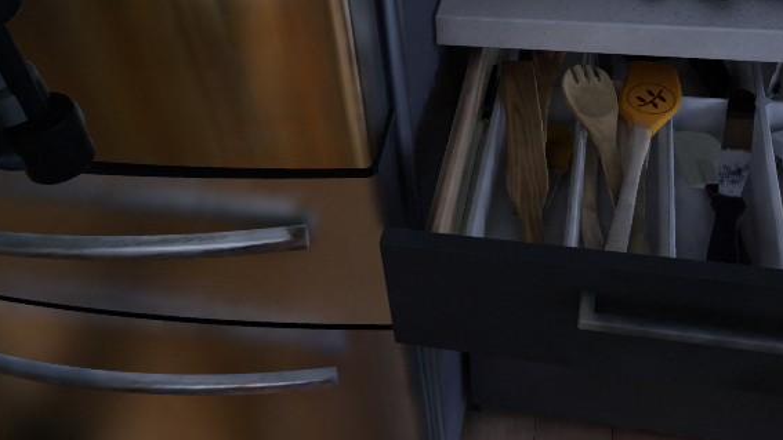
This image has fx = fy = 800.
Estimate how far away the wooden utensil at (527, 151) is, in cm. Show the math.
Physical size: about 4.0 cm
Edges: (508, 153), (545, 151)
Size in pixels = sqrt((545 - 508)^2 + (153 - 151)^2) = 37 px
Distance from the camera = focal length * physical size / size in pixels = 800 * 4.0 / 37 = 86.5 cm
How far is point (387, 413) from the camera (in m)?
1.042
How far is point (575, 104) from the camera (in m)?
0.876
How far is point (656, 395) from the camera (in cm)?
127.9
